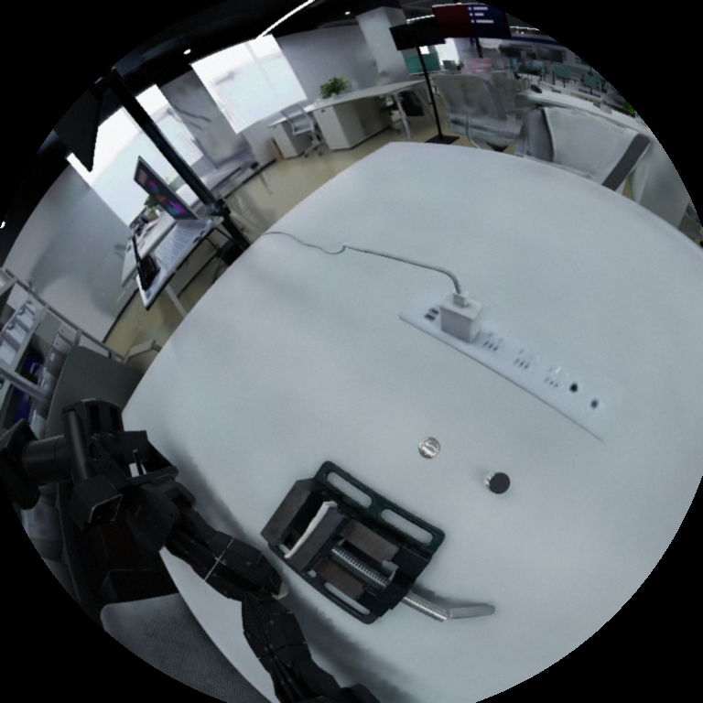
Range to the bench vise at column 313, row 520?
194 millimetres
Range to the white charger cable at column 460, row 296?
228 millimetres
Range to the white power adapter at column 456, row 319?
252 millimetres
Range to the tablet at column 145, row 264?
533 millimetres
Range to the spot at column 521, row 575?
140 millimetres
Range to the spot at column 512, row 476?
195 millimetres
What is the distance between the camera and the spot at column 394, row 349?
306 millimetres
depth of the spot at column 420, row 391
271 millimetres
